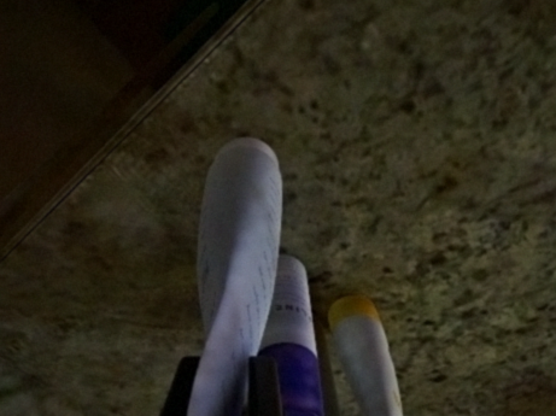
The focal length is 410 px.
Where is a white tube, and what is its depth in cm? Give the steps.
Location: (353, 353)
Opposite edges: (354, 396), (396, 382)
Size in pixels = √((396 − 354)² + (396 − 382)²) = 44 px
Actual size ≈ 2.5 cm
Depth = focal length × actual size / size in pixels = 410 × 2.5 / 44 = 23.3 cm
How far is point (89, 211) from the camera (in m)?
0.263
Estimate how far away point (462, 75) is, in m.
0.213
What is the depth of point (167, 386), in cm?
36.0
